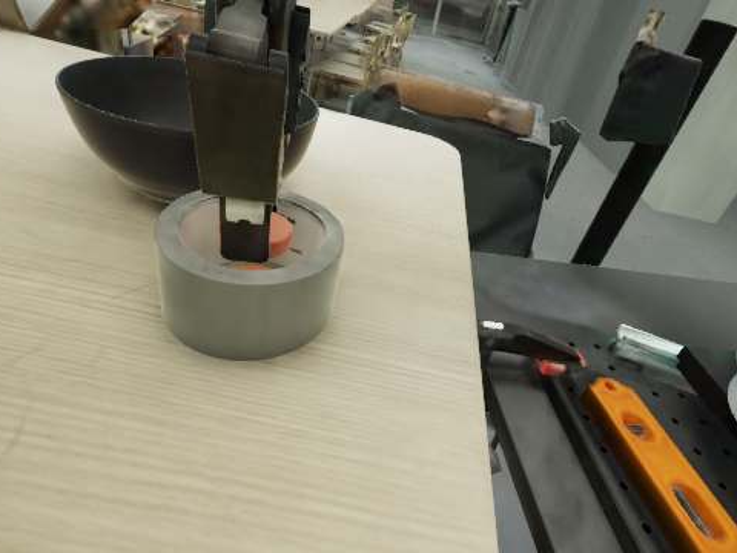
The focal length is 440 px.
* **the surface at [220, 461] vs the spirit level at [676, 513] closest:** surface at [220, 461]
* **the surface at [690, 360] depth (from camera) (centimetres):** 33
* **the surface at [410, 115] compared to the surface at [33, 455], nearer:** surface at [33, 455]
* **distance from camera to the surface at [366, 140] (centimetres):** 51
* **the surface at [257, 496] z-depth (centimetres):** 17
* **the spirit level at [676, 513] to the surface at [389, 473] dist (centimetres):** 18
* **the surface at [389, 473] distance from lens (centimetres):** 18
